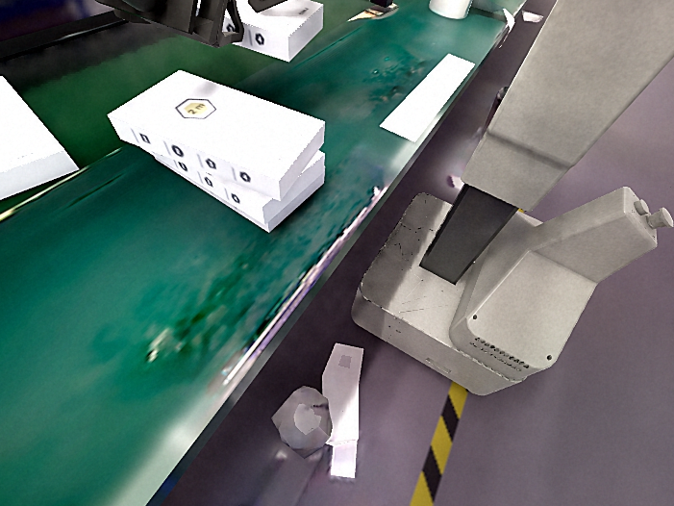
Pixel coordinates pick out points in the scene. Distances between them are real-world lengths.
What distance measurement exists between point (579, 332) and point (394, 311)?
2.732 feet

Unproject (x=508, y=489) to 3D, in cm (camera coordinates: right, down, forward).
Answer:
(48.6, 66.1, 85.2)

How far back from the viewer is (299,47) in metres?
0.403

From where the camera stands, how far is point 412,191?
148.0 cm

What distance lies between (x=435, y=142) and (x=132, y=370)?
5.794 ft

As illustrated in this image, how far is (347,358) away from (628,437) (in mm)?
933

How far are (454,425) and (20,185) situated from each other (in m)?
1.086

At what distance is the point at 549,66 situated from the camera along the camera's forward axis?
1.388 ft

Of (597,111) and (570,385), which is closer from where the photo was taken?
(597,111)

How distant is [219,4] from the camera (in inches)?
12.04

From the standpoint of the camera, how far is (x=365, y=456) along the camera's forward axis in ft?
2.867

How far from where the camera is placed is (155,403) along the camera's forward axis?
26.6cm

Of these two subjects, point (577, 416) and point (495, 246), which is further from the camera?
point (577, 416)

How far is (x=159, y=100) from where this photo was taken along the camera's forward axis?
1.147ft

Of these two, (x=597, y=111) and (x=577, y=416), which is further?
(x=577, y=416)

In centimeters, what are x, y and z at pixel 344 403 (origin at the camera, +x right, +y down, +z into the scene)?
(2.9, 43.6, 91.2)

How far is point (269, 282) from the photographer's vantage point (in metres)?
0.336
